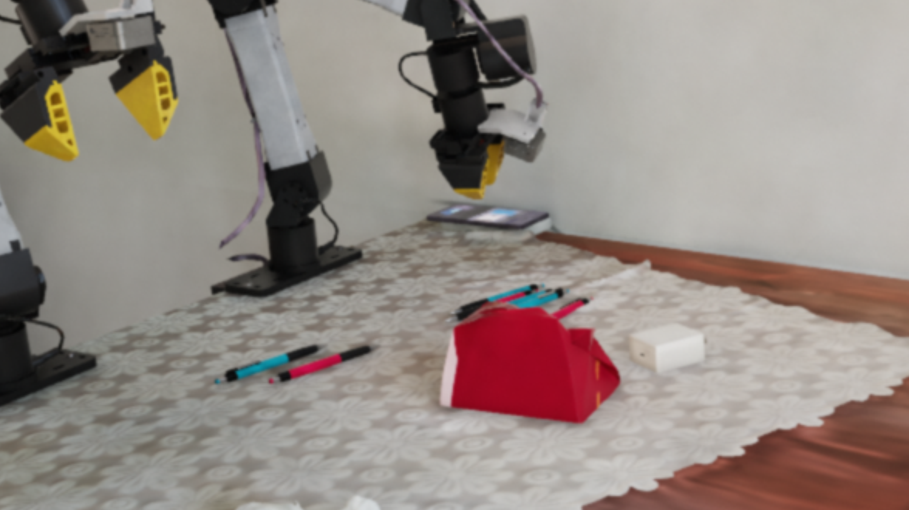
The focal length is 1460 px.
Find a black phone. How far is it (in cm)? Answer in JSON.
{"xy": [456, 214], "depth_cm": 204.6}
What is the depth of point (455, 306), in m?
1.708
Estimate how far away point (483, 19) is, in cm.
179.2
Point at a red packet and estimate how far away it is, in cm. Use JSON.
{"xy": [540, 365], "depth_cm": 136.6}
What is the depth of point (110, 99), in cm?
256.0
